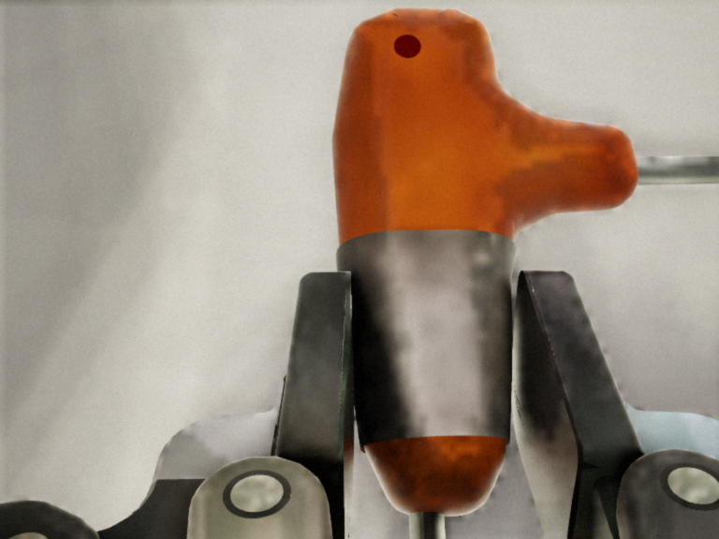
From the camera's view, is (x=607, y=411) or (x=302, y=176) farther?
(x=302, y=176)

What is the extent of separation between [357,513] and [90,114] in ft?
0.306

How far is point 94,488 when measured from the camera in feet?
0.484

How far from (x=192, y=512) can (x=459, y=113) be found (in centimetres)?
6.8

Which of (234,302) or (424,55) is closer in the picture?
(424,55)

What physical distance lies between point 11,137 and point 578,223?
0.112m

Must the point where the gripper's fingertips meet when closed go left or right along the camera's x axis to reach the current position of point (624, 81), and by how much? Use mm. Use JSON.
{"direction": "right", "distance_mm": 44}

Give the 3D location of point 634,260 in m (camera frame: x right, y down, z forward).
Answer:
(0.052, -0.002, 0.159)

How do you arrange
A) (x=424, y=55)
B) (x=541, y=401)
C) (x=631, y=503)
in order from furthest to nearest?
(x=424, y=55), (x=541, y=401), (x=631, y=503)

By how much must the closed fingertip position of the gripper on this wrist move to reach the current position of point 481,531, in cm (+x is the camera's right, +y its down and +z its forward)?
(1.1, 3.6, 2.7)

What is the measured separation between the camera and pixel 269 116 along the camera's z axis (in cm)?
16.7

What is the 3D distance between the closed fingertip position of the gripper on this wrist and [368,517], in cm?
4.5

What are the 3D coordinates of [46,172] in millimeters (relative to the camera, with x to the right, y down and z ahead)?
(-61, -19, 164)

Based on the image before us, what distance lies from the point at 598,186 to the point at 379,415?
0.046 metres

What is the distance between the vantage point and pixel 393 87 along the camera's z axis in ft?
0.388

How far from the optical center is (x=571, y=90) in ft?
0.555

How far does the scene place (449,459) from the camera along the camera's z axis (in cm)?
10.2

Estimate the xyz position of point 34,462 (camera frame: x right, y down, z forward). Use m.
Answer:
(-0.058, 0.034, 0.149)

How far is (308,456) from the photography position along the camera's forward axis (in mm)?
81

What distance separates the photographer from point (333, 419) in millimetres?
85

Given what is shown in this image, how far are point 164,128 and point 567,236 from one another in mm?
82

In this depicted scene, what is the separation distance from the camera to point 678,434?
8.7 centimetres

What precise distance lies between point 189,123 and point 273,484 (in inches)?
4.28

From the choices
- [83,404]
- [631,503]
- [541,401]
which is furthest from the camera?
[83,404]

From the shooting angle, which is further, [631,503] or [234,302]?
[234,302]

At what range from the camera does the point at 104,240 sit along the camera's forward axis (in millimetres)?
160

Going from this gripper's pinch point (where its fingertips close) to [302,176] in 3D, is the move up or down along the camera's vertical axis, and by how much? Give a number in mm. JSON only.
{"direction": "up", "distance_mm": 27}
